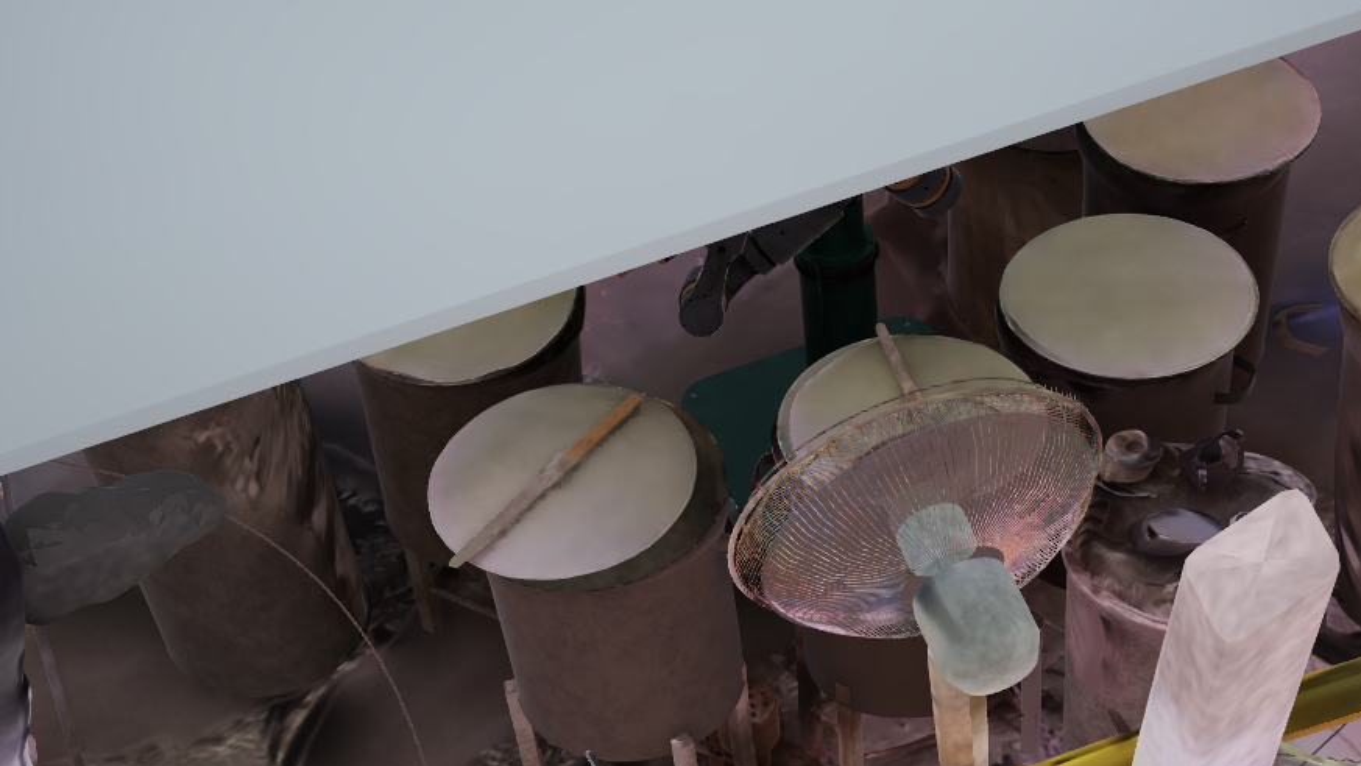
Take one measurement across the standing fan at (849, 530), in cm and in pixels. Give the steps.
Actual size ≈ 36.3 cm
Endpoints: (753, 490), (1027, 604)
Size in pixels = √((1027 − 753)² + (604 − 490)²) = 297 px
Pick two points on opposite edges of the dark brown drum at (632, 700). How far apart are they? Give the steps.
Actual size ≈ 39.1 cm
Endpoints: (513, 720), (746, 682)
Size in pixels = √((746 − 513)² + (720 − 682)²) = 236 px
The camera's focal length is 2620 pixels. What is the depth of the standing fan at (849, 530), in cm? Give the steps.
Distance = focal length × actual size / size in pixels = 2620 × 36.3 / 297 = 320.2 cm
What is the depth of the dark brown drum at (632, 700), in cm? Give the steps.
Distance = focal length × actual size / size in pixels = 2620 × 39.1 / 236 = 434.1 cm
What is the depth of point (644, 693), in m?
4.017
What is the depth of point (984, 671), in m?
3.181
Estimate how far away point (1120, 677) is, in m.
3.768
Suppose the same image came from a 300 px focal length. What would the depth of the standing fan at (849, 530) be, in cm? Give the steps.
Distance = focal length × actual size / size in pixels = 300 × 36.3 / 297 = 36.7 cm
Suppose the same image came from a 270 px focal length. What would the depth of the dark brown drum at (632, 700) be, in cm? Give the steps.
Distance = focal length × actual size / size in pixels = 270 × 39.1 / 236 = 44.7 cm
